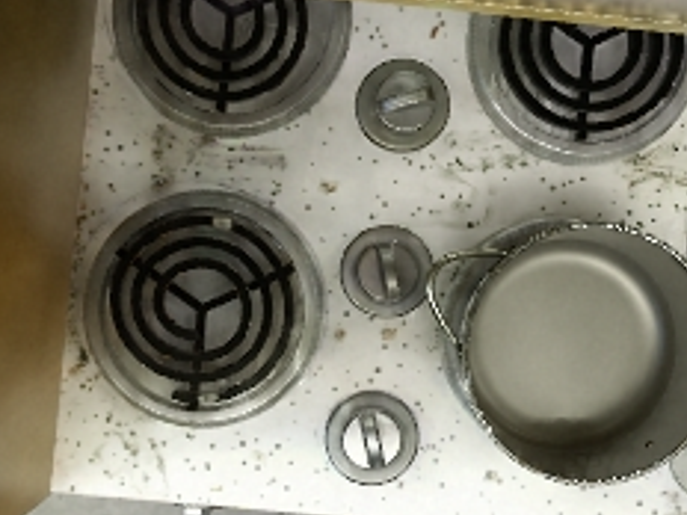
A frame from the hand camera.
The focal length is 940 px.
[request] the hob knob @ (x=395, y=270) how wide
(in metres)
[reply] Roughly 0.034 m.
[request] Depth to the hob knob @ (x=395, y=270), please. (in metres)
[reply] Roughly 0.516 m.
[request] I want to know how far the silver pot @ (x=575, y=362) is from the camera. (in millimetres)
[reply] Roughly 521 mm.
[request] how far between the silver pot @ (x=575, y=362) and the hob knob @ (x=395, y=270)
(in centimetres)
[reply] Roughly 11.3 cm.
